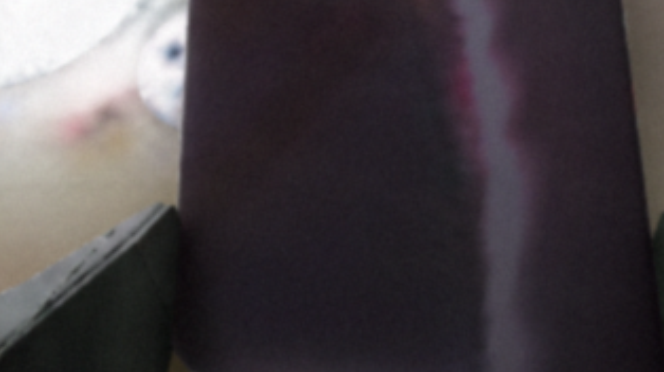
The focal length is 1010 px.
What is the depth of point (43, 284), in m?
0.107
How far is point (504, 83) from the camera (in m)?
0.156
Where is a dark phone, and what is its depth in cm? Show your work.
Position in the image: (449, 208)
Edge pixels: (183, 62), (630, 62)
Size in pixels = 630 − 183 = 447 px
Actual size ≈ 7.0 cm
Depth = focal length × actual size ÷ size in pixels = 1010 × 7.0 ÷ 447 = 15.8 cm
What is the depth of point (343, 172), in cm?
15.0
